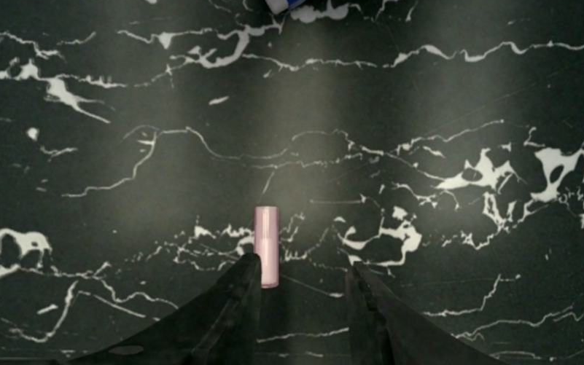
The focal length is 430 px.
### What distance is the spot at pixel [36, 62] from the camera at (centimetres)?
About 22.3 cm

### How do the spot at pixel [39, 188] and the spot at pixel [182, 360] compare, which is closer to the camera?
The spot at pixel [182, 360]

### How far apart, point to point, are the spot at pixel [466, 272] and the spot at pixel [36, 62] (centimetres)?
About 24.3 cm

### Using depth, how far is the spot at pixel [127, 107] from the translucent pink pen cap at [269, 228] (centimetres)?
About 9.5 cm

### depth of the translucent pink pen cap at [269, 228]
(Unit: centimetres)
About 21.0 cm

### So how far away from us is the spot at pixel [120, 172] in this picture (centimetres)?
About 22.4 cm

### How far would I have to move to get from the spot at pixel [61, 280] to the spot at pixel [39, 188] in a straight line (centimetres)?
About 4.9 cm

